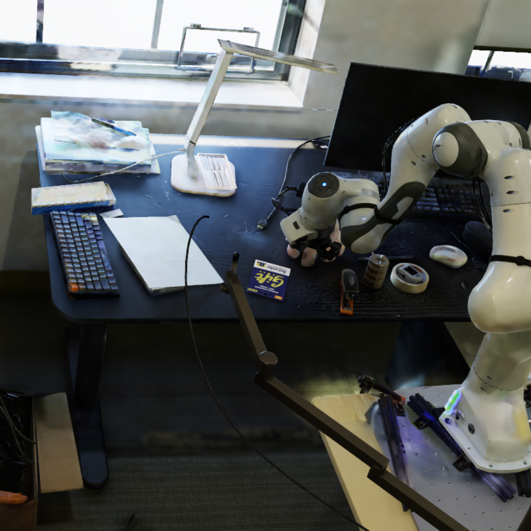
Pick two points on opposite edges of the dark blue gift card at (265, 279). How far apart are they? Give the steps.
Physical span ≈ 9.1 cm
Edges: (251, 275), (286, 285)
Span in the image = √((286 − 251)² + (285 − 275)²) = 36 px
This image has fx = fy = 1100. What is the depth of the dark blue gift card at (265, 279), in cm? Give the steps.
Depth = focal length × physical span / span in the image = 1100 × 9.1 / 36 = 278.1 cm
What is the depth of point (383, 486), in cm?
182.0
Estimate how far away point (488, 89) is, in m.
2.921
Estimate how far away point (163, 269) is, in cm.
268.1
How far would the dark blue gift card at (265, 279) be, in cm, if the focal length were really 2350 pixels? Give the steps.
Depth = focal length × physical span / span in the image = 2350 × 9.1 / 36 = 594.0 cm
